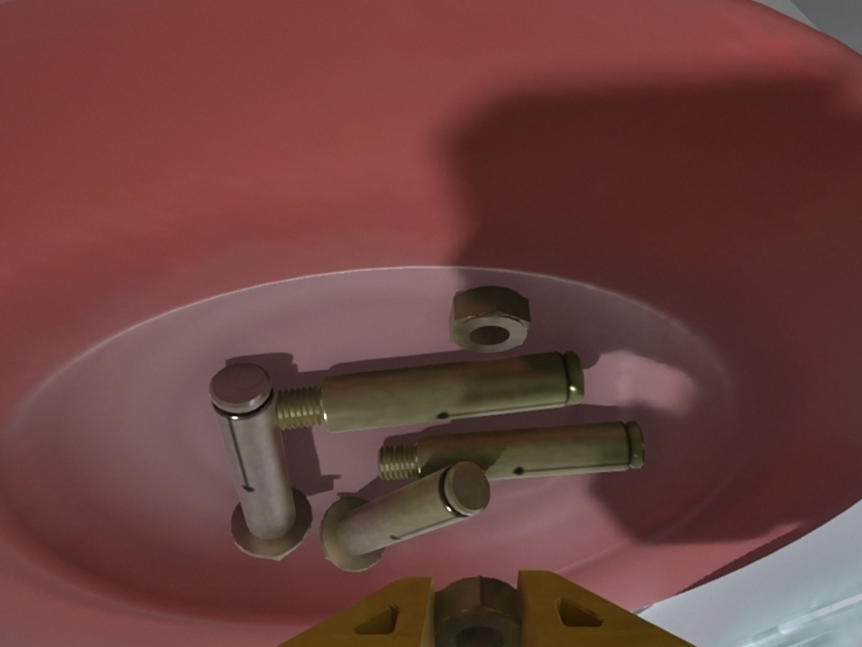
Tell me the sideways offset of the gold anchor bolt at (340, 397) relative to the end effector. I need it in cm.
Left 2.6 cm.
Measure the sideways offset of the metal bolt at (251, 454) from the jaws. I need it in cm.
Left 4.3 cm.
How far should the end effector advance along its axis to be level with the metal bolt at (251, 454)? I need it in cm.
3.3 cm.
